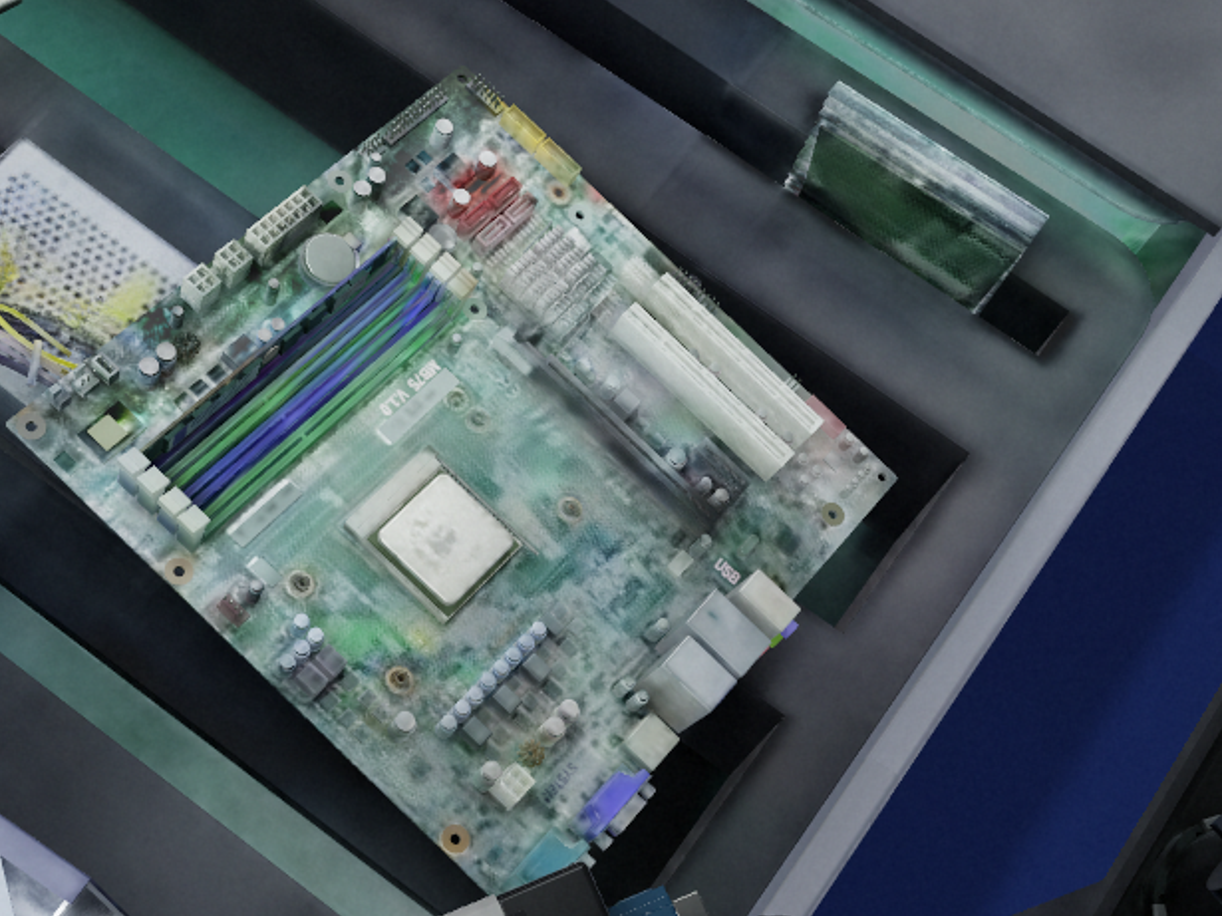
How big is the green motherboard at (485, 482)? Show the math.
True size ≈ 24.2 cm
Opposite edges: (233, 238), (716, 707)
Size in pixels = √((716 − 233)² + (707 − 238)²) = 673 px
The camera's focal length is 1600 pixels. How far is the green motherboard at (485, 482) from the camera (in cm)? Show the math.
Depth = focal length × true size / size in pixels = 1600 × 24.2 / 673 = 57.5 cm
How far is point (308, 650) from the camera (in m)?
0.548
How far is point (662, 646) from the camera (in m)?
0.584
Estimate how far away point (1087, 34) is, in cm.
70.1
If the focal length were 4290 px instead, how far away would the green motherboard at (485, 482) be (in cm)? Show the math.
Depth = focal length × true size / size in pixels = 4290 × 24.2 / 673 = 154.3 cm
